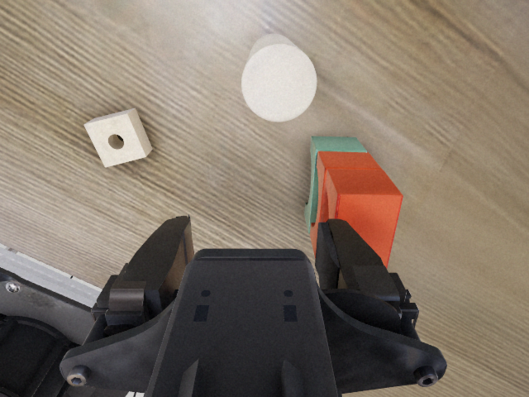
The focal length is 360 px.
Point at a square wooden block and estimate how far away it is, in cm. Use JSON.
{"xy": [109, 125], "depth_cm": 21.9}
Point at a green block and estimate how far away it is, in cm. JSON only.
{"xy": [312, 206], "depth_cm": 23.0}
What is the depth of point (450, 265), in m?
0.286
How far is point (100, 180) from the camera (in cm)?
25.2
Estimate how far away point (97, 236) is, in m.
0.273
